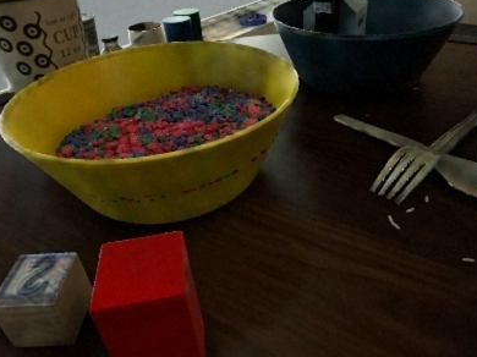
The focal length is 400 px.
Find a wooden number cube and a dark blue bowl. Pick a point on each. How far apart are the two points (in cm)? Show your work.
Wooden number cube: pixel (45, 308), depth ≈ 16.1 cm
Dark blue bowl: pixel (362, 69), depth ≈ 33.2 cm
Difference in the image plane ≈ 22.0 cm
Depth difference = 33.2 - 16.1 = 17.1 cm
Straight-line distance = sqrt(difference in the image plane^2 + depth difference^2) = sqrt(22.0^2 + 17.1^2) = 27.9 cm
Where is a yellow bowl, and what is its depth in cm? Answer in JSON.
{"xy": [34, 115], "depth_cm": 25.2}
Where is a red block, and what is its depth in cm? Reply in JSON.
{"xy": [170, 324], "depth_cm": 13.2}
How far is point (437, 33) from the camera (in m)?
0.316
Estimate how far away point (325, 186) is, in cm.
25.9
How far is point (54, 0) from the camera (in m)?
0.304
